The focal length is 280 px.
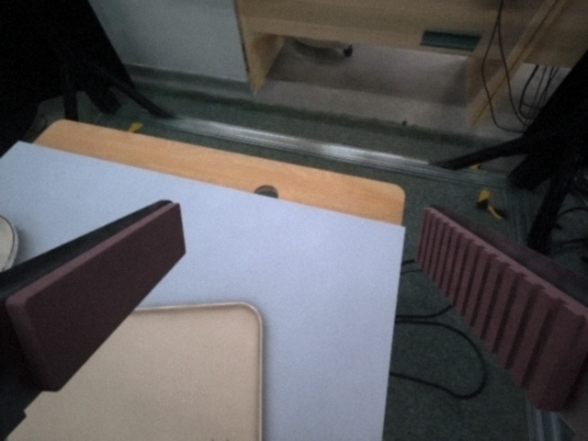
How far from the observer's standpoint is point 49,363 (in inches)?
1.84

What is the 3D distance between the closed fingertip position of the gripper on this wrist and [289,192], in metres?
0.417

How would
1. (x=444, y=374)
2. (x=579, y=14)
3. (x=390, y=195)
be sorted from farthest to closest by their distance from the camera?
(x=579, y=14), (x=444, y=374), (x=390, y=195)

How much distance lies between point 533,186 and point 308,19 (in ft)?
3.874

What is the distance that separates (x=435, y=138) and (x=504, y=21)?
484 mm

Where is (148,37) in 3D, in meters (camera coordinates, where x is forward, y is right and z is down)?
(1.469, -0.770, -0.969)

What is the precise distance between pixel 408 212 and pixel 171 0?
1.436 metres

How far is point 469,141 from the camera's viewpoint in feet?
4.437

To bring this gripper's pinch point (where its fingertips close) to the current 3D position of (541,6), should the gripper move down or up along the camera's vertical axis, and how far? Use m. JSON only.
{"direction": "up", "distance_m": 0.745}

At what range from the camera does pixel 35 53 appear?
1.238m

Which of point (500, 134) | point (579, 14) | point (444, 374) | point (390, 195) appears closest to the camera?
point (390, 195)

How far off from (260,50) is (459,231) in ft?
5.687

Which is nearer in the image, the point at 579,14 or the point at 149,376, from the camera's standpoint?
the point at 149,376

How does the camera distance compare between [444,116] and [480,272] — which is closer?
[480,272]

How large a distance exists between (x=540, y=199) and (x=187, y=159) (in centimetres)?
140.4

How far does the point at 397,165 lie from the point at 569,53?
731 millimetres

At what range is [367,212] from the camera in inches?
19.57

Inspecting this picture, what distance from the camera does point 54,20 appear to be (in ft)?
3.713

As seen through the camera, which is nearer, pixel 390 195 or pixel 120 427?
pixel 120 427

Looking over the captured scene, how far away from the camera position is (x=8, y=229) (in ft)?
1.515

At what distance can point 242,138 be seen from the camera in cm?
137.1

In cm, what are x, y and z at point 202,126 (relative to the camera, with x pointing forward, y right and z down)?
(142.4, -46.8, -48.3)

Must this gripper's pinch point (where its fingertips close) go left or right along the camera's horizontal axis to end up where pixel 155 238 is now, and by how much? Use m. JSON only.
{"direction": "left", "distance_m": 0.042}

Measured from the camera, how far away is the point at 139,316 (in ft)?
1.308

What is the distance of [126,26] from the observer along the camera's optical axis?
145.0 centimetres

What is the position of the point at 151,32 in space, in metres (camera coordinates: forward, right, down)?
(1.442, -0.741, -0.975)

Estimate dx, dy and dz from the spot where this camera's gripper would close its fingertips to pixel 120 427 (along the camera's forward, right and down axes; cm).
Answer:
(22.5, -21.2, 25.1)
